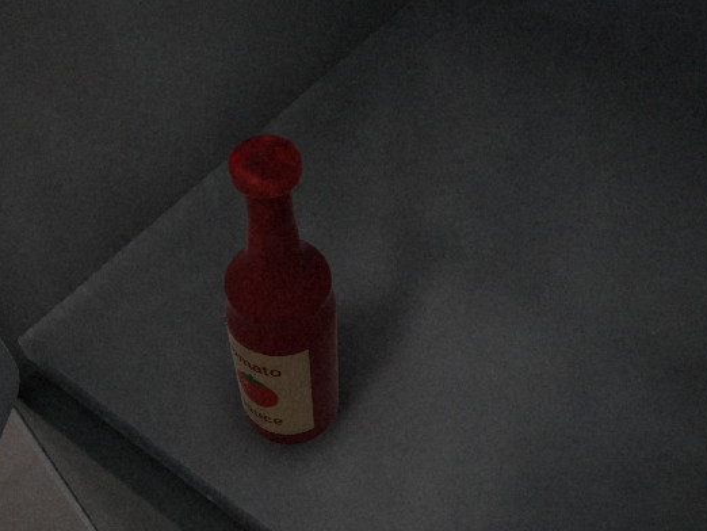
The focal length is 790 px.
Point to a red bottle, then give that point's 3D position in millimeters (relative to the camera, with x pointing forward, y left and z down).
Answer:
[274, 266], at (194, 20, 0)

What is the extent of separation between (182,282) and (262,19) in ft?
0.358

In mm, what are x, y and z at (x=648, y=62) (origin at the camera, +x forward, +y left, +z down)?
(377, -140, -97)

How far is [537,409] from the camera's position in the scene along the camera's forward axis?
261 millimetres

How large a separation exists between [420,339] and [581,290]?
6.4 centimetres

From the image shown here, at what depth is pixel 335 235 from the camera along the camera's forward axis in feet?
1.010

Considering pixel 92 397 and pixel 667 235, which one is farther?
pixel 667 235

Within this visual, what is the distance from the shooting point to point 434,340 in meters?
0.277

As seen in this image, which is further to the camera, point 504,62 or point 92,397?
point 504,62

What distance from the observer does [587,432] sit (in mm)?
256

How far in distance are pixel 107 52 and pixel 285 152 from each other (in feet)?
0.352

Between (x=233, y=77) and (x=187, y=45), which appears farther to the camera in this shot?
(x=233, y=77)

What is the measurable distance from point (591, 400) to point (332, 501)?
9.2cm

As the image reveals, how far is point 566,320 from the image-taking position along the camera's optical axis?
0.283 metres

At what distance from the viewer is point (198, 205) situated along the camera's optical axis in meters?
0.317

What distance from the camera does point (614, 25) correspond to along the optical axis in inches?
15.14

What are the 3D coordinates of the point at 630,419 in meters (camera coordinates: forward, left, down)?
(0.259, -0.090, 0.050)

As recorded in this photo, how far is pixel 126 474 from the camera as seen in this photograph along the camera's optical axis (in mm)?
255
